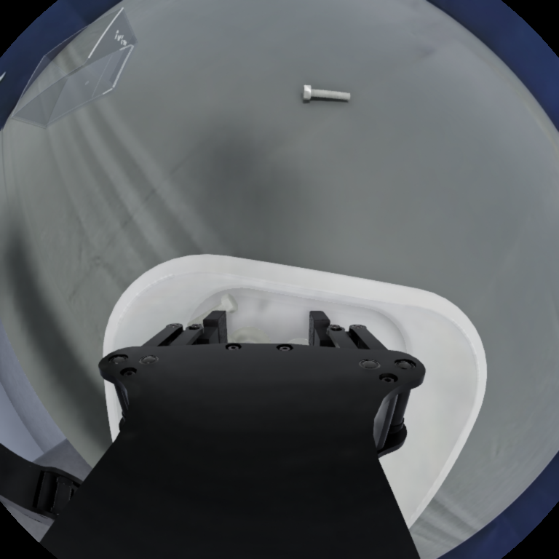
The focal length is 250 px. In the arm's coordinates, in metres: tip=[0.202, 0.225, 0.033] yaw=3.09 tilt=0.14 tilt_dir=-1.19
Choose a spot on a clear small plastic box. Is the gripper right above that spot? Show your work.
Clear small plastic box: pixel (100, 80)
Spot straight below the gripper: (269, 324)
Offset right in the picture ≈ -0.147 m
Offset up in the picture ≈ 0.195 m
Picture right, in the arm's axes = (cos(yaw), sin(yaw)) = (cos(3.09), sin(3.09)) = (-0.999, 0.052)
Picture up, in the arm's axes = (-sin(yaw), cos(yaw)) = (-0.052, -0.999)
Move = offset right × picture right + offset up × picture up = -0.147 × (-0.999, 0.052) + 0.195 × (-0.052, -0.999) = (0.137, -0.202) m
Target = tip + move = (0.202, 0.225) + (0.137, -0.202) = (0.339, 0.023) m
Distance to move = √(0.137² + (-0.202)²) = 0.244 m
Lined up (within 0.02 m)? 0.244 ≥ 0.02, so no
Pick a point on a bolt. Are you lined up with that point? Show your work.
Bolt: pixel (322, 94)
Spot straight below the gripper: (269, 324)
Offset right in the picture ≈ 0.034 m
Offset up in the picture ≈ 0.149 m
Picture right, in the arm's axes = (cos(yaw), sin(yaw)) = (cos(3.09), sin(3.09)) = (-0.999, 0.052)
Picture up, in the arm's axes = (-sin(yaw), cos(yaw)) = (-0.052, -0.999)
Move = offset right × picture right + offset up × picture up = 0.034 × (-0.999, 0.052) + 0.149 × (-0.052, -0.999) = (-0.042, -0.147) m
Target = tip + move = (0.202, 0.225) + (-0.042, -0.147) = (0.160, 0.078) m
Distance to move = √((-0.042)² + (-0.147)²) = 0.153 m
Lined up (within 0.02 m)? 0.153 ≥ 0.02, so no
